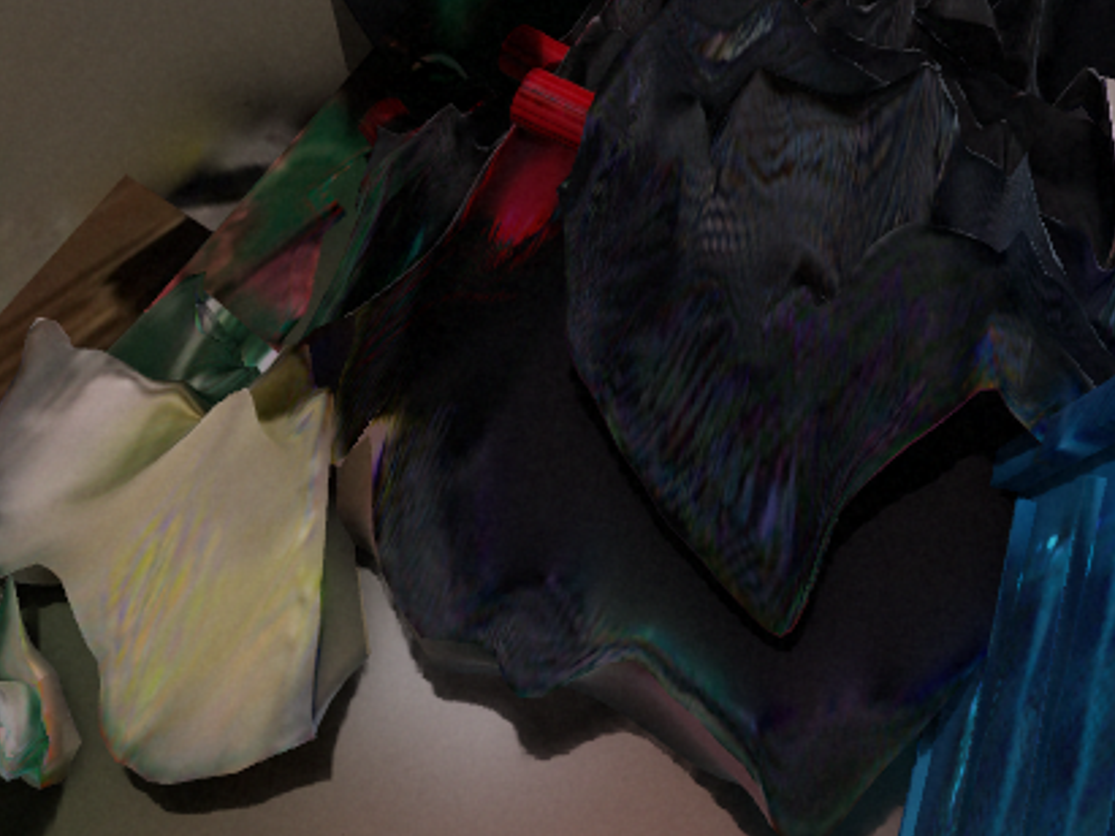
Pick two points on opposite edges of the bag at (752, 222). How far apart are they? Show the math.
Actual size ≈ 26.4 cm
Opposite edges: (610, 64), (935, 426)
Apparent size = √((935 − 610)² + (426 − 64)²) = 486 px
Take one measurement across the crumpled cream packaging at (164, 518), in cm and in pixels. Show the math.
Actual size ≈ 30.3 cm
Opposite edges: (0, 402), (363, 660)
Apparent size = √((363 − 0)² + (660 − 402)²) = 445 px
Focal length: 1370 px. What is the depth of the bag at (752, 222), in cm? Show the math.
Depth = focal length × actual size ÷ apparent size = 1370 × 26.4 ÷ 486 = 74.4 cm
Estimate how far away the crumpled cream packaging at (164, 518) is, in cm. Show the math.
Depth = focal length × actual size ÷ apparent size = 1370 × 30.3 ÷ 445 = 93.3 cm
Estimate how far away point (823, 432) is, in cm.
74.0
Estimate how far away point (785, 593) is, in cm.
74.3
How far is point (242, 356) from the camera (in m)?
0.973
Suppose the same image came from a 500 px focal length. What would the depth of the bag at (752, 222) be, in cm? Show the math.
Depth = focal length × actual size ÷ apparent size = 500 × 26.4 ÷ 486 = 27.2 cm
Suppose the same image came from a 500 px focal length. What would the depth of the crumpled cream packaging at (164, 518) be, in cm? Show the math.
Depth = focal length × actual size ÷ apparent size = 500 × 30.3 ÷ 445 = 34.0 cm
